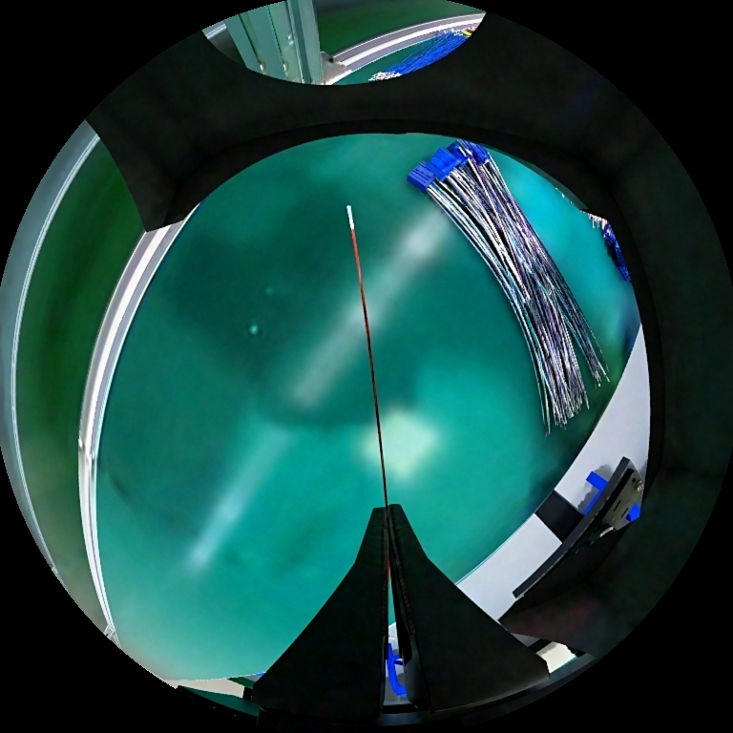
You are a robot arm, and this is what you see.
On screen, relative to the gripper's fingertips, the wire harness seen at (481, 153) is higher.
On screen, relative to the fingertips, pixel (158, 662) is lower.
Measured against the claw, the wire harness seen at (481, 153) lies right.
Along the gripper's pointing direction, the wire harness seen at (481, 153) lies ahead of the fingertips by 0.115 metres.
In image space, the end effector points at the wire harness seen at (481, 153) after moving up.
